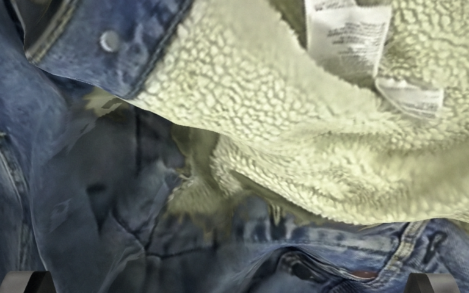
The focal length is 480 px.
**Question:** Give me the fingertip distance to the spot at (106, 175).
a. 22.6 inches b. 10.4 inches c. 2.2 inches d. 4.8 inches
**Answer:** b

**Question:** Distance the end effector must still advance to draw level with the spot at (98, 145)?
a. 8.8 inches b. 5.4 inches
**Answer:** a

**Question:** Is the target, the spot at (259, 247), left or right of where the fingers are?
a. left b. right
**Answer:** b

**Question:** How far forward, along the gripper's axis, is the spot at (259, 247) from the tips of the jaws?
a. 12.7 inches b. 6.8 inches
**Answer:** b

**Question:** Is the spot at (98, 145) to the gripper's left or to its right?
a. right b. left
**Answer:** b

